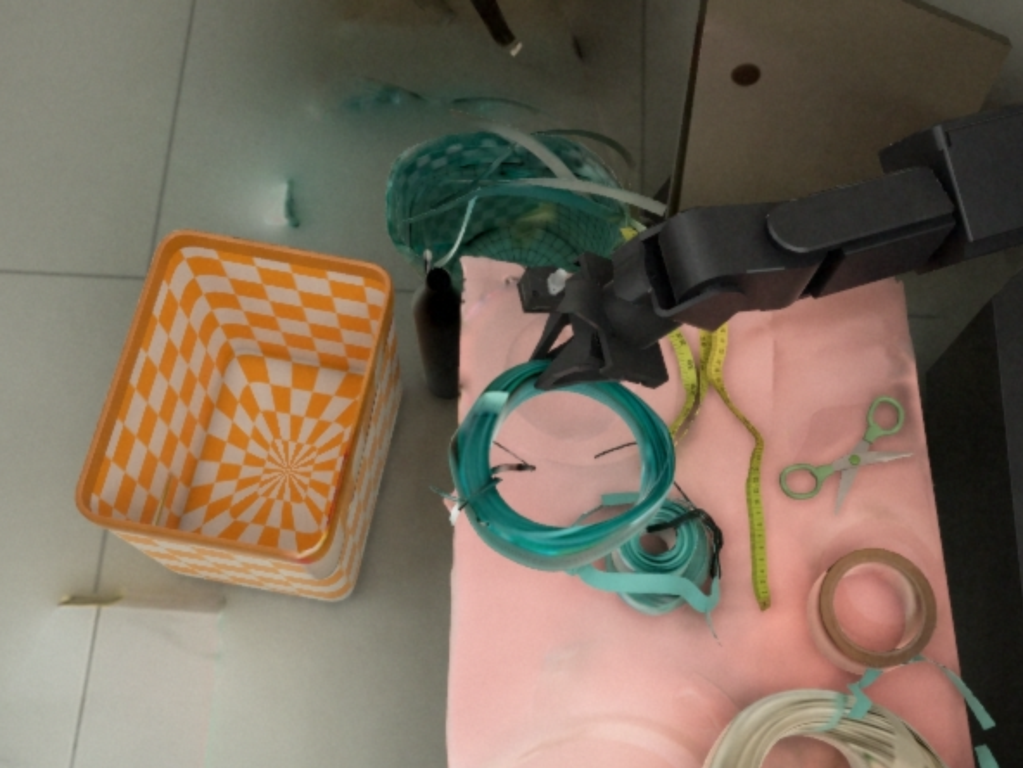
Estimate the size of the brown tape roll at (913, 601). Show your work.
Real size: about 11.0 cm
Edges: (813, 639), (929, 582)
Size in the image = sqrt((929 - 813)^2 + (639 - 582)^2) = 129 px
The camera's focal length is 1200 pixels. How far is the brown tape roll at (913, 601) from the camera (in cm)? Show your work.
Distance = focal length * real size / size in the image = 1200 * 11.0 / 129 = 102.3 cm
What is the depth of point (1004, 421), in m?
1.186
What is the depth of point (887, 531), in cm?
108.8
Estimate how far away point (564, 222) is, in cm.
147.3
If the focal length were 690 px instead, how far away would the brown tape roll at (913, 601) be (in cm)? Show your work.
Distance = focal length * real size / size in the image = 690 * 11.0 / 129 = 58.8 cm
